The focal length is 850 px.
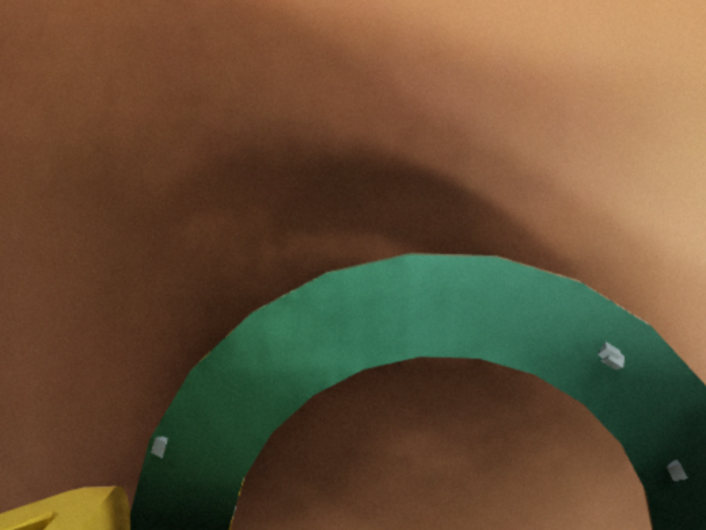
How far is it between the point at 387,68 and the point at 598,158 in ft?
0.105

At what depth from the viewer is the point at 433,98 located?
0.383 feet

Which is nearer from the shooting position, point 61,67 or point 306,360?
point 306,360

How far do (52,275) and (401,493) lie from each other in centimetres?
5.9

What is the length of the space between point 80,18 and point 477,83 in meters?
0.055

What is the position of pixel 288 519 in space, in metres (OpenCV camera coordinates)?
(-0.009, 0.037, 0.126)

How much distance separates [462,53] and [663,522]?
0.065 m

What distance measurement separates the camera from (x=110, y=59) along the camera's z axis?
118mm

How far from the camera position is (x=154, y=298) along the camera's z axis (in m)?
0.122

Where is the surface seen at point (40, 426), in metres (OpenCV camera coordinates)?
(-0.045, 0.023, 0.125)

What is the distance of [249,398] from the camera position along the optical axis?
9.0 cm

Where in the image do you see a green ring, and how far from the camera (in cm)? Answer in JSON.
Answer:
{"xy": [178, 489], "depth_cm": 9.2}

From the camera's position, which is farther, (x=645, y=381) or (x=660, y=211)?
(x=660, y=211)

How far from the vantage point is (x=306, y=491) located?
125 mm

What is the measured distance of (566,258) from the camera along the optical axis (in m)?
0.119

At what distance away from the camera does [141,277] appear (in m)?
0.122

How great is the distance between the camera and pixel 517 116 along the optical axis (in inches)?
4.59
